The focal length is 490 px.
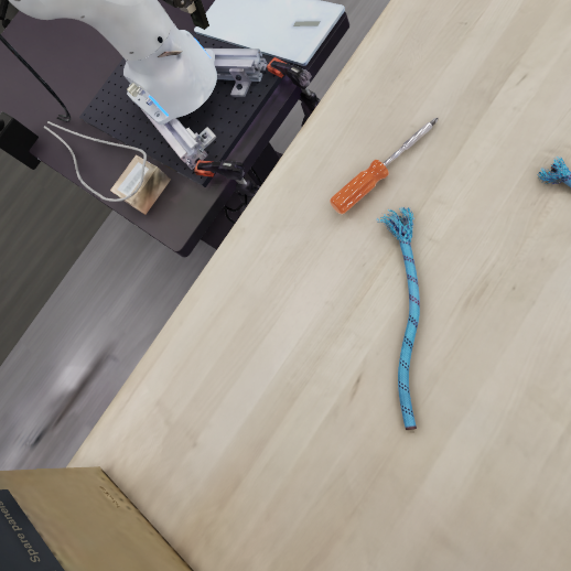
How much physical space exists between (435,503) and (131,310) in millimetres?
1509

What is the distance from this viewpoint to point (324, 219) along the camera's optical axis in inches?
27.53

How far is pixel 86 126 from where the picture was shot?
1170 mm

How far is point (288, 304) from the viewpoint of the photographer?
0.68 metres

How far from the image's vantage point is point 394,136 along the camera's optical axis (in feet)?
2.31

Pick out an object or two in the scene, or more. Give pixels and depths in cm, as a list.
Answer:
- small carton (162, 180): 99.1 cm
- orange screwdriver (364, 180): 66.2 cm
- white rectangular slab (277, 25): 103.2 cm

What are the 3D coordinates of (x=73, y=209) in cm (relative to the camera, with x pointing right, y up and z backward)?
(-94.6, 33.7, -214.4)

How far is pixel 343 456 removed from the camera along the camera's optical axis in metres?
0.59

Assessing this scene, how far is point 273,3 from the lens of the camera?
105.9cm

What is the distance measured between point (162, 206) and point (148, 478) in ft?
1.77

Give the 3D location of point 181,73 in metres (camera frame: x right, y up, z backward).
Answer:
(-0.194, 0.396, -0.899)

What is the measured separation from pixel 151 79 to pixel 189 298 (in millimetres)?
443

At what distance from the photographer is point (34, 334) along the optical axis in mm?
1984

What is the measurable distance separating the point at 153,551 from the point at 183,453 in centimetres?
11.8

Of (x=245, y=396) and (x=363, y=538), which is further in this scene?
(x=245, y=396)

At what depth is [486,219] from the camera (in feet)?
2.04

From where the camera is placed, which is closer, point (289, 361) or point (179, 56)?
point (289, 361)

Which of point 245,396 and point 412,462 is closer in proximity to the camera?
point 412,462
